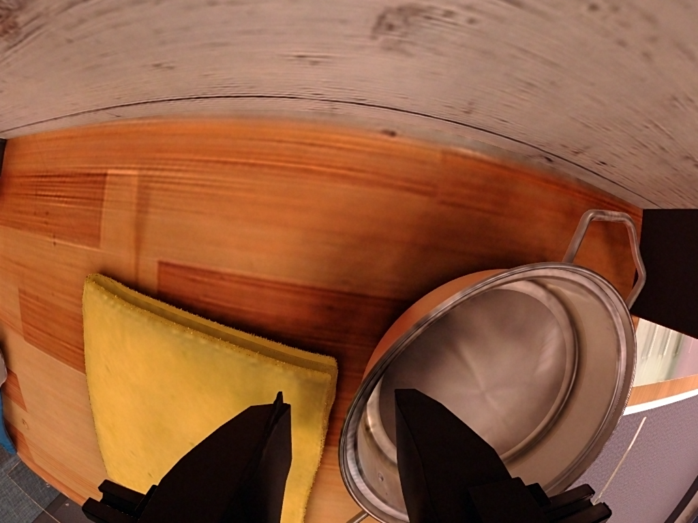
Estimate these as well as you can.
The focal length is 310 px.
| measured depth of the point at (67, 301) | 0.096 m |
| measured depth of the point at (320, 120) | 0.089 m |
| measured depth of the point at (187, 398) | 0.090 m |
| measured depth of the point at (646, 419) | 0.775 m |
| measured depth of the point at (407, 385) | 0.097 m |
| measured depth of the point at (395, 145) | 0.090 m |
